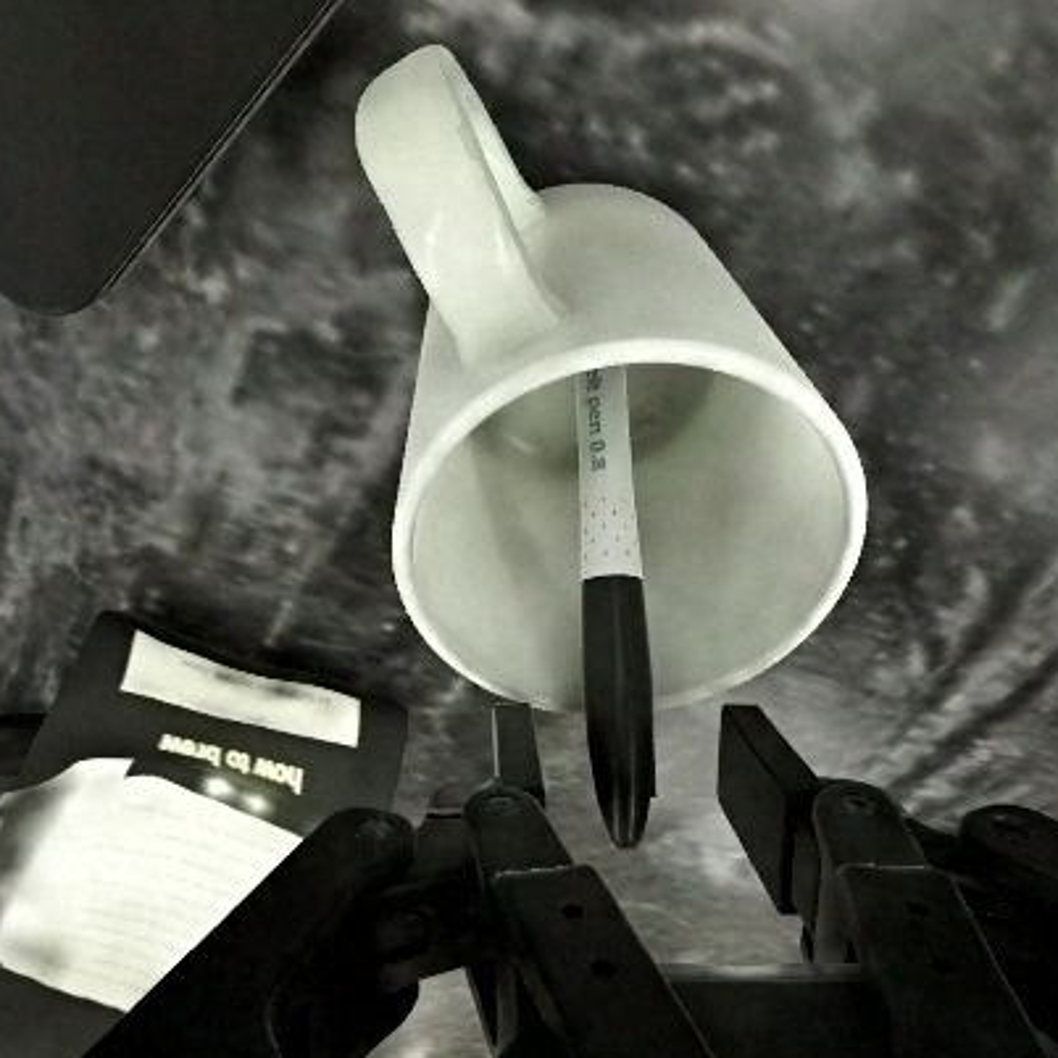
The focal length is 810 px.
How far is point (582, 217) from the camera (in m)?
0.169
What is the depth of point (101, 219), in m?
0.172
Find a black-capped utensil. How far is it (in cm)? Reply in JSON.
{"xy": [619, 717], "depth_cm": 15.0}
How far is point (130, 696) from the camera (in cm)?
25.4
